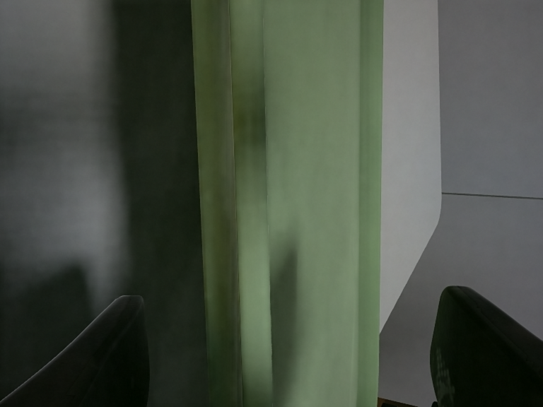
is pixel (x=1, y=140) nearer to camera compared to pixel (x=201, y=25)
No
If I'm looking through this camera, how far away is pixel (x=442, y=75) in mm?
Approximately 540 millimeters
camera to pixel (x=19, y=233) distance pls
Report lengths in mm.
Approximately 136 millimeters
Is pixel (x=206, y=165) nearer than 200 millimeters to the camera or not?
Yes
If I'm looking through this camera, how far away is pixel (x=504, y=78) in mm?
Approximately 516 millimeters
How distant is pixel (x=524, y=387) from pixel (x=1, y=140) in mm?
Approximately 118 millimeters
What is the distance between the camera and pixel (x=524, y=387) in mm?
Approximately 82 millimeters
